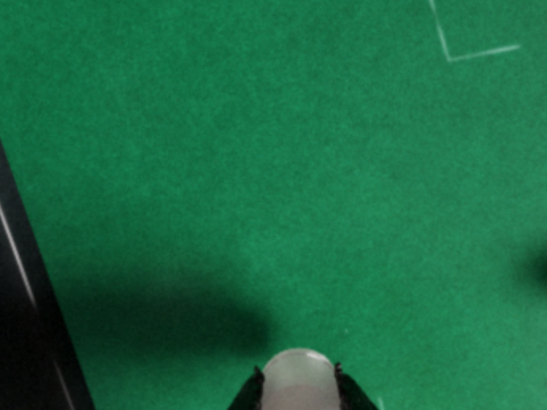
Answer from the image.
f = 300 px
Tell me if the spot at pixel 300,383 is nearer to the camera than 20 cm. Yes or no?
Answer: Yes
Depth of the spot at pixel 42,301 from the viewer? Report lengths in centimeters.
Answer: 14.8 cm
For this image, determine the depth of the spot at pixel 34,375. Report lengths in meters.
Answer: 0.153 m
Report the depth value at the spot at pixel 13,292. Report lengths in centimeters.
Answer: 14.3 cm
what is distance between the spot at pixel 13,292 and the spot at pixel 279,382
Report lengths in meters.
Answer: 0.117 m
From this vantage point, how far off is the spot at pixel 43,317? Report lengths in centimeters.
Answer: 14.8 cm
